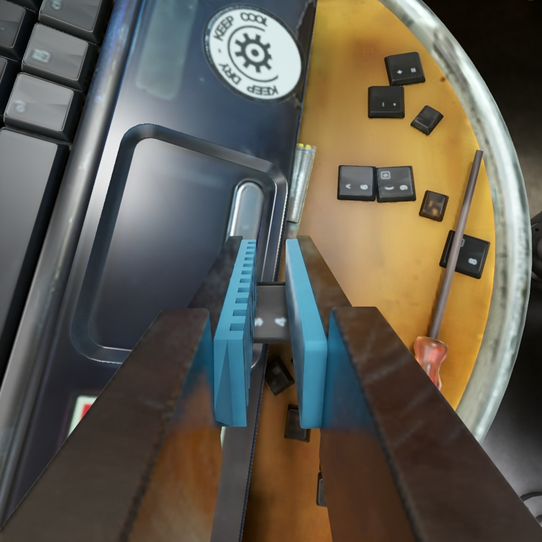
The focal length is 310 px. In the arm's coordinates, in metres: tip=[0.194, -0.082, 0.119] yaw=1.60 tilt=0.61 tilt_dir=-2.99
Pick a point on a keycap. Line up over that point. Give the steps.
Keycap: at (397, 182)
Going straight down, the gripper lands at: (275, 281)
Gap right in the image ≈ 0.056 m
Gap up in the image ≈ 0.050 m
Image right, in the arm's axes = (cos(yaw), sin(yaw)) = (cos(1.60), sin(1.60)) = (-0.029, 1.000)
Image up, in the arm's axes = (-sin(yaw), cos(yaw)) = (-1.000, -0.029)
Move = gap right × image right + gap up × image up = 0.056 × (-0.029, 1.000) + 0.050 × (-1.000, -0.029) = (-0.052, 0.055) m
Goal = tip + move = (0.194, -0.082) + (-0.052, 0.055) = (0.142, -0.027) m
Length of the move = √((-0.052)² + 0.055²) = 0.076 m
Lined up already (within 0.02 m)? 0.076 ≥ 0.02, so no
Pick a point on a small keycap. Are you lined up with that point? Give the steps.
Small keycap: at (431, 118)
Going straight down, the gripper lands at: (275, 281)
Gap right in the image ≈ 0.075 m
Gap up in the image ≈ 0.084 m
Image right, in the arm's axes = (cos(yaw), sin(yaw)) = (cos(1.60), sin(1.60)) = (-0.029, 1.000)
Image up, in the arm's axes = (-sin(yaw), cos(yaw)) = (-1.000, -0.029)
Move = gap right × image right + gap up × image up = 0.075 × (-0.029, 1.000) + 0.084 × (-1.000, -0.029) = (-0.086, 0.073) m
Goal = tip + move = (0.194, -0.082) + (-0.086, 0.073) = (0.108, -0.009) m
Length of the move = √((-0.086)² + 0.073²) = 0.113 m
Lined up (within 0.02 m)? 0.113 ≥ 0.02, so no
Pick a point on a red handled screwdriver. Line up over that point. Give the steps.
Red handled screwdriver: at (427, 358)
Going straight down, the gripper lands at: (275, 281)
Gap right in the image ≈ 0.058 m
Gap up in the image ≈ -0.029 m
Image right, in the arm's axes = (cos(yaw), sin(yaw)) = (cos(1.60), sin(1.60)) = (-0.029, 1.000)
Image up, in the arm's axes = (-sin(yaw), cos(yaw)) = (-1.000, -0.029)
Move = gap right × image right + gap up × image up = 0.058 × (-0.029, 1.000) + (-0.029) × (-1.000, -0.029) = (0.027, 0.059) m
Goal = tip + move = (0.194, -0.082) + (0.027, 0.059) = (0.221, -0.023) m
Length of the move = √(0.027² + 0.059²) = 0.065 m
Lined up already (within 0.02 m)? 0.065 ≥ 0.02, so no
